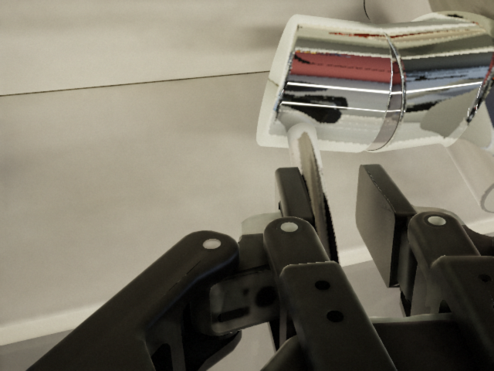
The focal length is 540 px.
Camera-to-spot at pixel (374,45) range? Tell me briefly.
Around 7.1 inches.
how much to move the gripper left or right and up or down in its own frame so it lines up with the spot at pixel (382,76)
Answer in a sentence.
It's 0.8 inches right and 1.3 inches up.
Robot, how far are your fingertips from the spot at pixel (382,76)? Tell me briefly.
1.7 inches from the fingertips.
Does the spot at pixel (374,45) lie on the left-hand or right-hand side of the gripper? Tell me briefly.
Right for the spot at pixel (374,45).
